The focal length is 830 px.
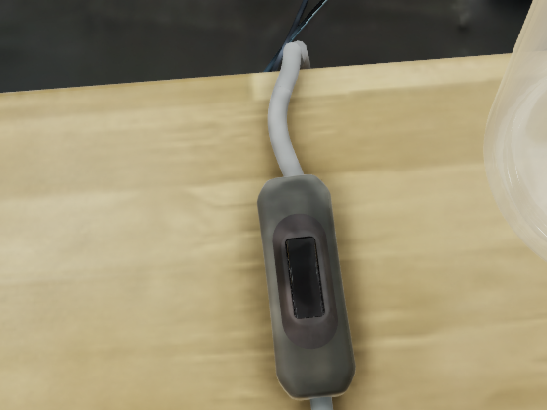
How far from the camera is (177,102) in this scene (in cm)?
26.9

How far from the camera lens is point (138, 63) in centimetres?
109.3

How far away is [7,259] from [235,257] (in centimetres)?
7.2

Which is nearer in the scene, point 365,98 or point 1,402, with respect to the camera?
point 1,402

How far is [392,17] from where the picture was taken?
43.08 inches

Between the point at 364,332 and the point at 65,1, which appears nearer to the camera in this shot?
the point at 364,332

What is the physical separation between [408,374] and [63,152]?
127mm

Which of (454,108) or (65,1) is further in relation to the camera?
(65,1)

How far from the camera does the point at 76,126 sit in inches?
10.58

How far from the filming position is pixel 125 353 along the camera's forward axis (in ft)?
0.812

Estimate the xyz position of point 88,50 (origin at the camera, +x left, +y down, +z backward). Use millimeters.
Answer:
(252, -209, -1102)

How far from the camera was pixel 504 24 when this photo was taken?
1084 mm

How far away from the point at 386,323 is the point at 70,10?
97.8 cm

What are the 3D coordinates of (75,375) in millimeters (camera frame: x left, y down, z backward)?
(59, 50, -246)

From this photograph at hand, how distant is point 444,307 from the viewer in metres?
0.247

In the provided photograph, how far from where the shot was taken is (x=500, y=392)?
0.788 feet

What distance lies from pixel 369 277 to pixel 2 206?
0.118 m

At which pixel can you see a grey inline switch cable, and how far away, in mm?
(281, 137), 257 mm
